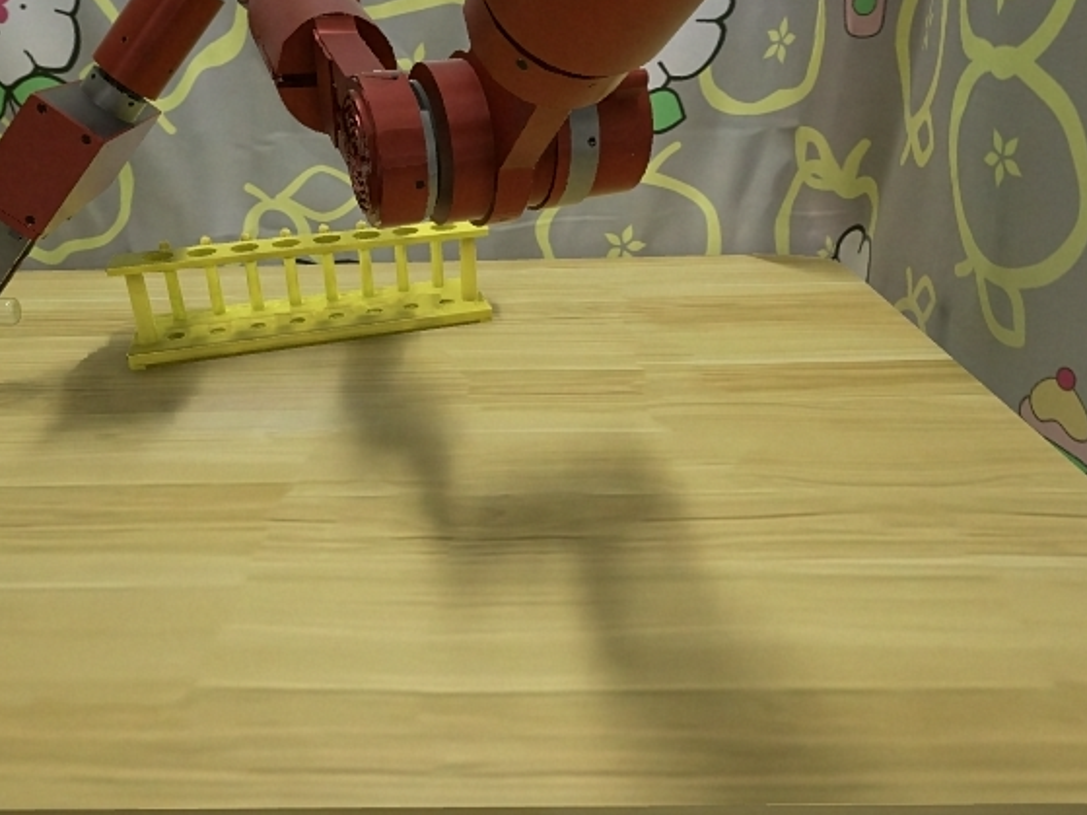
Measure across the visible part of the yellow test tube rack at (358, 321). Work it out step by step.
Actual size ≈ 27.2 cm
Opposite edges: (132, 308), (476, 261)
Size in the image = √((476 - 132)² + (308 - 261)²) = 347 px
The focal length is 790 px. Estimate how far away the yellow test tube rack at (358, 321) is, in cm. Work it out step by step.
Depth = focal length · actual size / size in the image = 790 · 27.2 / 347 = 61.9 cm
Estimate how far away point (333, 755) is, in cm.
30.0
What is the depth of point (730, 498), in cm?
43.8
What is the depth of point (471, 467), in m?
0.473
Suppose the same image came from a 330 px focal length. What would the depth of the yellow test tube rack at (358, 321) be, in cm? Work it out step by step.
Depth = focal length · actual size / size in the image = 330 · 27.2 / 347 = 25.9 cm
